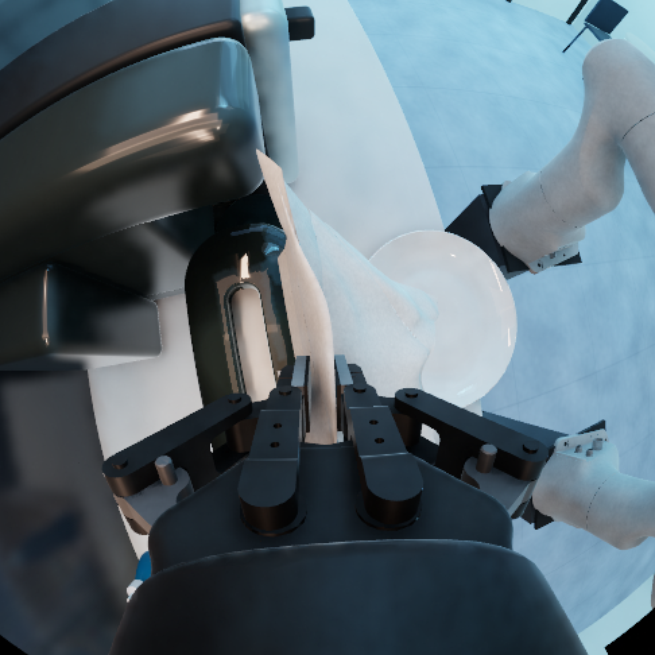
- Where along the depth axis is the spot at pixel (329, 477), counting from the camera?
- approximately 7.3 centimetres
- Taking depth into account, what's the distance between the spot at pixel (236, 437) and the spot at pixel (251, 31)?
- approximately 28.7 centimetres
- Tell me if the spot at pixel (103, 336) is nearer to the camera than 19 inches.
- yes
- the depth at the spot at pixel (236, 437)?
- approximately 10.7 centimetres
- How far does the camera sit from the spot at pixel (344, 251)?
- approximately 19.5 centimetres
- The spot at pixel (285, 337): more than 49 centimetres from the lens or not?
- no
